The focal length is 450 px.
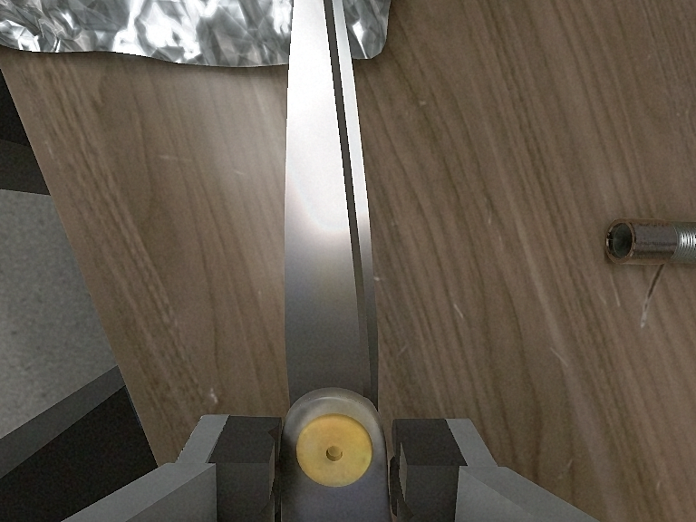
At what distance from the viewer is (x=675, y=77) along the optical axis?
231 millimetres

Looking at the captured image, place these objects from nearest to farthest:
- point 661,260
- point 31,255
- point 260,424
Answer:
point 260,424
point 661,260
point 31,255

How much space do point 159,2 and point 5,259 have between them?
3.733 feet

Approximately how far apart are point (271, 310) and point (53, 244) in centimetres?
107.4

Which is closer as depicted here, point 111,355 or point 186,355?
point 186,355

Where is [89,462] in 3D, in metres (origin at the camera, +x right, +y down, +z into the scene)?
(-0.301, 0.234, 0.518)

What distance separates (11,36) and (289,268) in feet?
0.732

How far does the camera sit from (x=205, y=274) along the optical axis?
0.229 meters

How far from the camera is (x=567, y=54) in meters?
0.228

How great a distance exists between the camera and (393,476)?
8.4 cm

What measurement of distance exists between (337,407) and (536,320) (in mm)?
186

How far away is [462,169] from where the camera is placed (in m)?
0.230

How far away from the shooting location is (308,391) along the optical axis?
0.085 meters

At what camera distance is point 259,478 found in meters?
0.069

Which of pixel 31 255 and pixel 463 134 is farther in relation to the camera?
pixel 31 255

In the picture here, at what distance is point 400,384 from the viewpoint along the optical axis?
236mm

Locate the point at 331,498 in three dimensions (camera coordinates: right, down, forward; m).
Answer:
(-0.003, 0.045, 0.085)

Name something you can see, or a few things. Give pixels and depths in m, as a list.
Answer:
- threaded metal cylinder (670, 237): 0.213 m
- scissors (333, 207): 0.080 m
